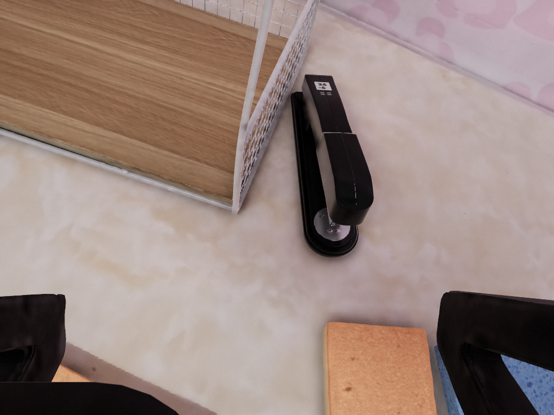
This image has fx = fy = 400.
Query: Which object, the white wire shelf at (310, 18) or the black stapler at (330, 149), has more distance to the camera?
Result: the white wire shelf
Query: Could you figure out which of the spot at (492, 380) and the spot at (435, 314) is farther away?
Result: the spot at (435, 314)
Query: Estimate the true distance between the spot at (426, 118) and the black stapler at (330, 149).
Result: 15.8 cm
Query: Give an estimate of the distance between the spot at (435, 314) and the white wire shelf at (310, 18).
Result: 26.5 cm
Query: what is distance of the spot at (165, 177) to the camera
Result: 29.6 cm
